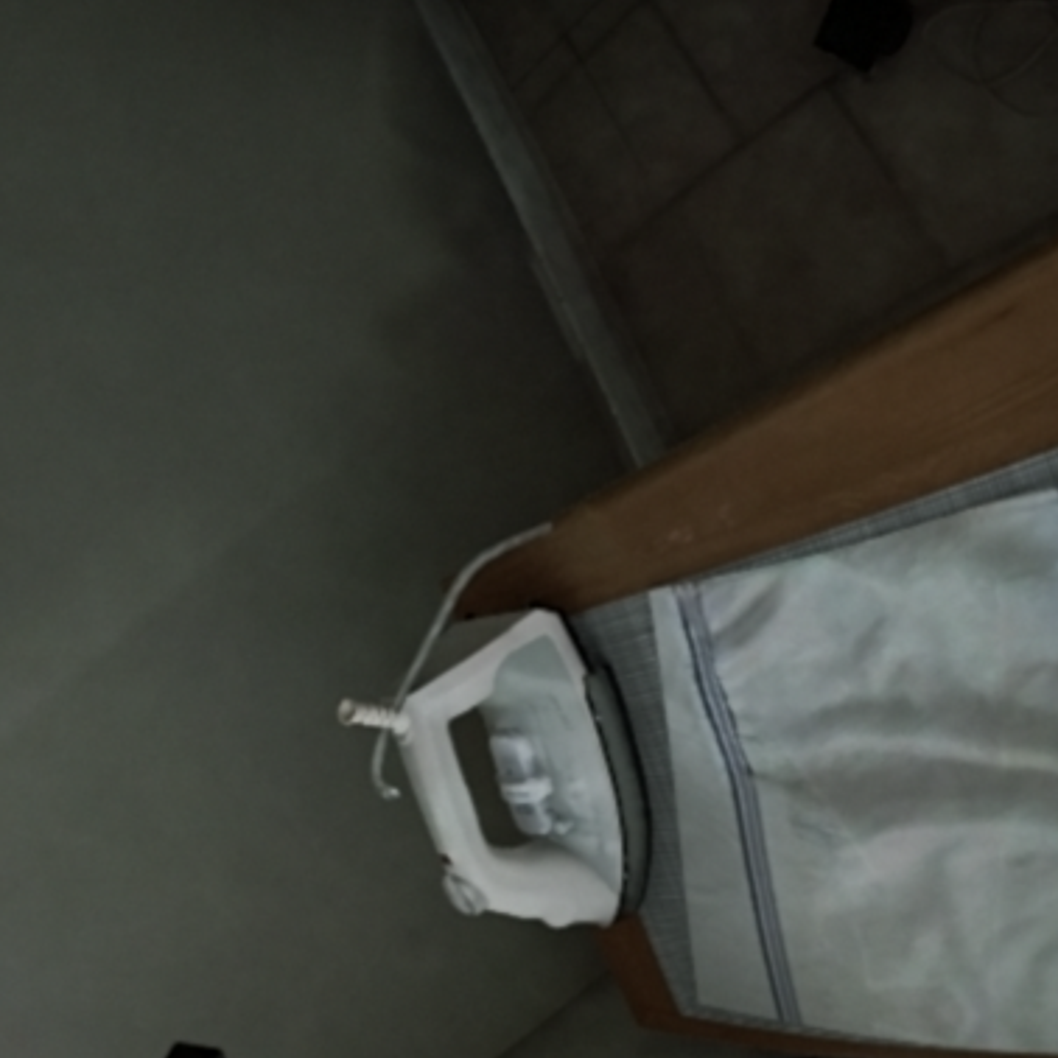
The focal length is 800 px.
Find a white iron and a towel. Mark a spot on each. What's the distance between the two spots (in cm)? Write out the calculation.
White iron: pixel (541, 717), depth: about 48.9 cm
Towel: pixel (927, 818), depth: about 36.1 cm
Difference across the image: about 20.2 cm
Depth difference = 48.9 - 36.1 = 12.8 cm
Distance = sqrt(difference across the image^2 + depth difference^2) = sqrt(20.2^2 + 12.8^2) = 23.9 cm
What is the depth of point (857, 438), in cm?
35.2
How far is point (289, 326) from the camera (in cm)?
84.8
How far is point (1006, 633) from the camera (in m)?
0.313
